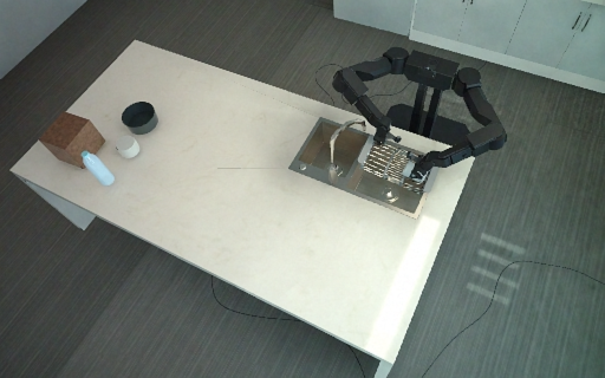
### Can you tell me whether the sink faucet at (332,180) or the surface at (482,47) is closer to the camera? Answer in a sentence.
The sink faucet at (332,180) is nearer.

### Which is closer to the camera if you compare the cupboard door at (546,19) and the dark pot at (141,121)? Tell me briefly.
Should be the dark pot.

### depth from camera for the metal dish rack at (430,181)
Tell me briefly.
Depth: 2.33 m.

